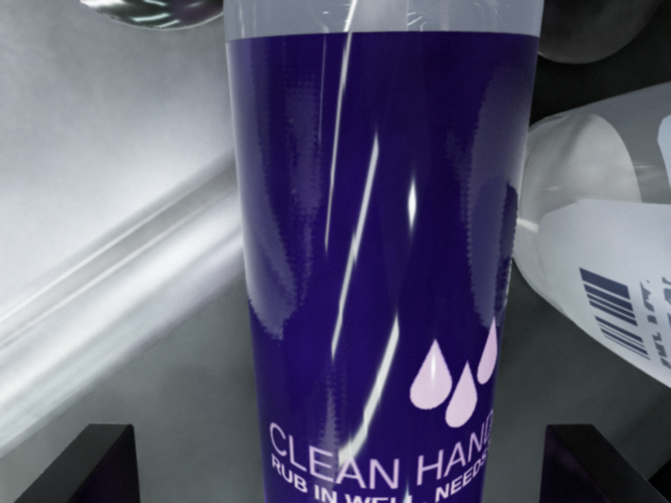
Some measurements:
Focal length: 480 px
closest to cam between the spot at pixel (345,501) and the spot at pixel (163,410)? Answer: The spot at pixel (345,501).
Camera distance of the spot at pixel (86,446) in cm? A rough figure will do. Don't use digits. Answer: Seven centimetres.
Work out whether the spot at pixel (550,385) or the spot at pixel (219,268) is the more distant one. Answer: The spot at pixel (550,385).
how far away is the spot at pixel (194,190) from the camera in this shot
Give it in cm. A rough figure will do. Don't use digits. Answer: Ten centimetres.
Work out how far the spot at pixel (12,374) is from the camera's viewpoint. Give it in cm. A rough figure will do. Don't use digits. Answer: Nine centimetres.
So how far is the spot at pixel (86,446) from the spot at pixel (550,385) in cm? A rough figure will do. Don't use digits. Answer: Fourteen centimetres.
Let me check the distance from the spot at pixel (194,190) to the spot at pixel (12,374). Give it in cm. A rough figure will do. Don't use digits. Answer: Five centimetres.
